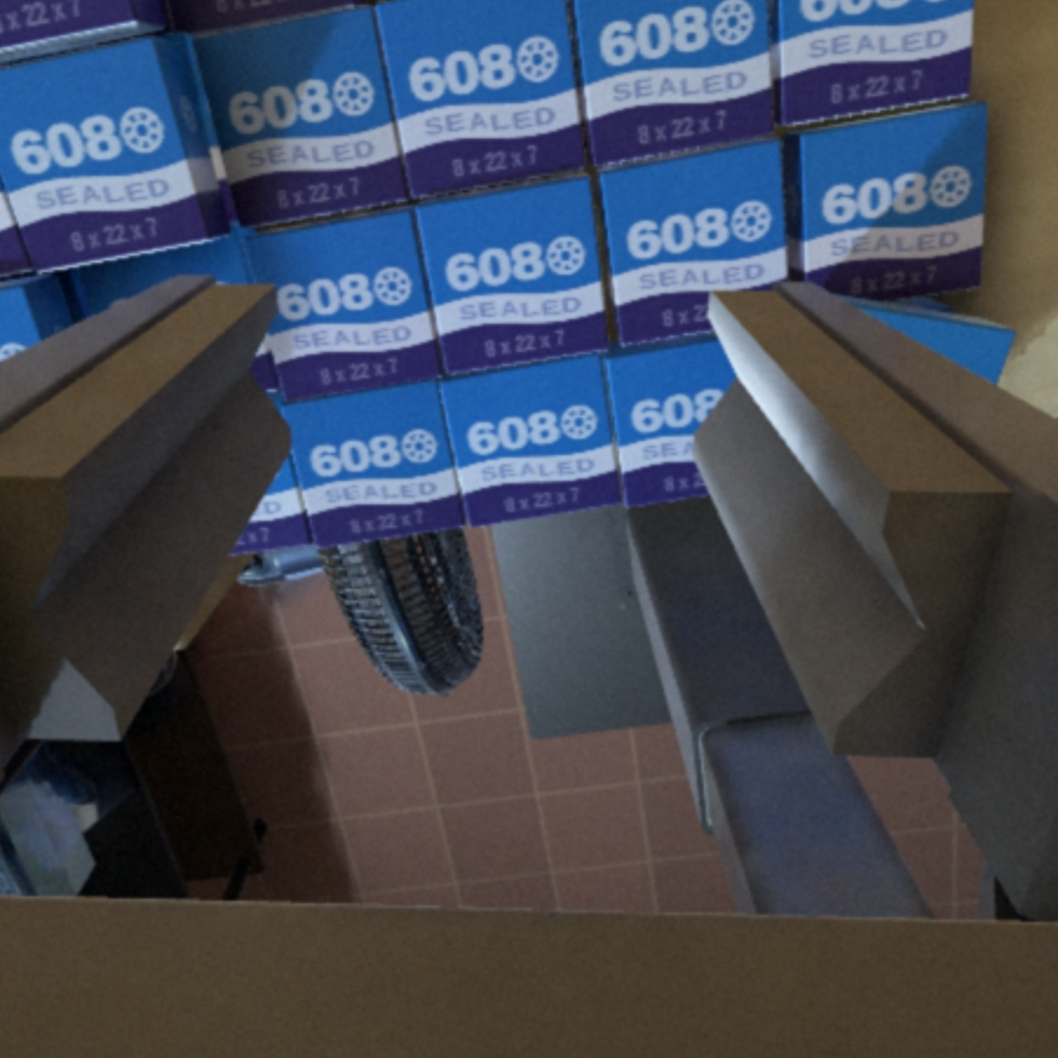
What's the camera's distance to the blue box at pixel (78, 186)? around 16.5 cm
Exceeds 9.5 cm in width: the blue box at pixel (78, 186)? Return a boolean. false
